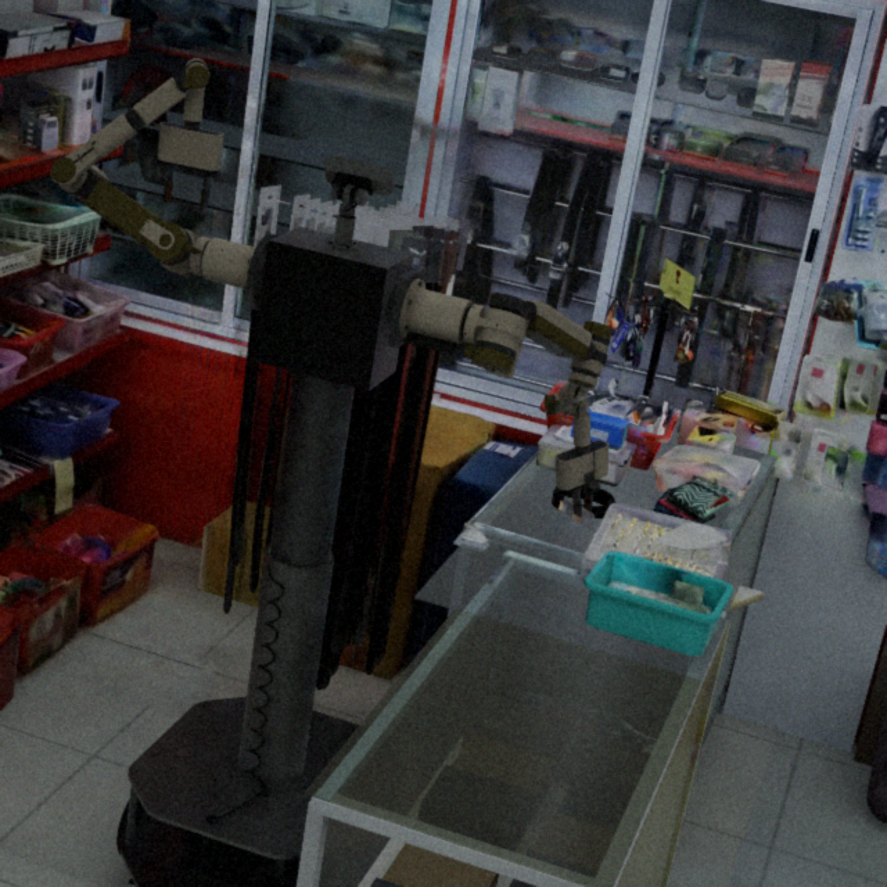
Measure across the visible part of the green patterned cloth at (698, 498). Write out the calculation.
Actual size: about 12.7 cm
Edges: (676, 487), (720, 509)
Size in pixels = sqrt((720 - 676)^2 + (509 - 487)^2) = 49 px
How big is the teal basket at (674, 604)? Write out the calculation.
Actual size: about 29.9 cm
Edges: (585, 582), (717, 621)
Size in pixels = sqrt((717 - 585)^2 + (621 - 582)^2) = 138 px
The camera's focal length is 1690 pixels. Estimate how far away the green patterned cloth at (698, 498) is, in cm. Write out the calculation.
Distance = focal length * actual size / size in pixels = 1690 * 12.7 / 49 = 438.0 cm
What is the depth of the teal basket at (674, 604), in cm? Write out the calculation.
Distance = focal length * actual size / size in pixels = 1690 * 29.9 / 138 = 366.2 cm
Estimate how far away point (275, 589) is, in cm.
380.0
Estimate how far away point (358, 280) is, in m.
3.505
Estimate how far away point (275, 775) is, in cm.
395.7
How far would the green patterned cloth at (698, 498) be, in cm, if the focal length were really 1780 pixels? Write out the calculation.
Distance = focal length * actual size / size in pixels = 1780 * 12.7 / 49 = 461.3 cm
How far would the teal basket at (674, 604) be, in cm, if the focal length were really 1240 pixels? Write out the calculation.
Distance = focal length * actual size / size in pixels = 1240 * 29.9 / 138 = 268.7 cm
